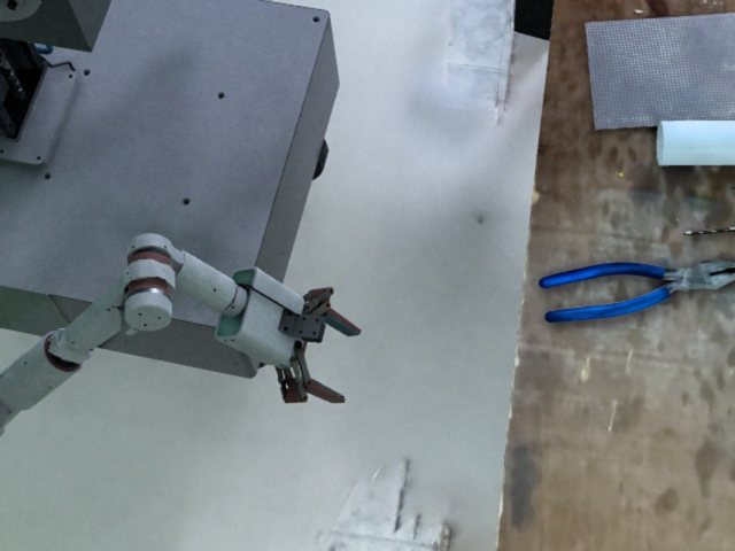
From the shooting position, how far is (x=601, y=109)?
143.9cm

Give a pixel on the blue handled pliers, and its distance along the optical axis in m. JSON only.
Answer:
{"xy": [696, 281], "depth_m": 1.335}

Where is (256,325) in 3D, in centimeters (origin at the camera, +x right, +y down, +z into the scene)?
(-12.1, 5.4, 141.8)

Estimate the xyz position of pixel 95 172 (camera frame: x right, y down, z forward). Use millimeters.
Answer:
(-406, -154, 1945)

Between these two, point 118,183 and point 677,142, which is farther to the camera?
point 118,183

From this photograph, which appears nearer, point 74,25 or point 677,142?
point 677,142

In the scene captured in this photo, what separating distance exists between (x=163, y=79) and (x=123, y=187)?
0.637 ft

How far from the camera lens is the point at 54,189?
1937mm

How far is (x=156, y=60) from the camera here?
202.4cm

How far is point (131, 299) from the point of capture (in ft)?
4.230

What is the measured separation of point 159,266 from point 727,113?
63.9cm

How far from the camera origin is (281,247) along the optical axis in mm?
2008

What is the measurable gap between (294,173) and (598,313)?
2.569 ft

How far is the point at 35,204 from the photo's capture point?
192.8 centimetres

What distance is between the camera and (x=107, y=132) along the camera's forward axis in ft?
6.475

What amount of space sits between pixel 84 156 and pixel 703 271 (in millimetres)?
1005

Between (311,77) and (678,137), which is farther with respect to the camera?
(311,77)

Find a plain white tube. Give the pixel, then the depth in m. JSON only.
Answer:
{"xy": [673, 136], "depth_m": 1.369}

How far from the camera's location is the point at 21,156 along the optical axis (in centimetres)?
194.7
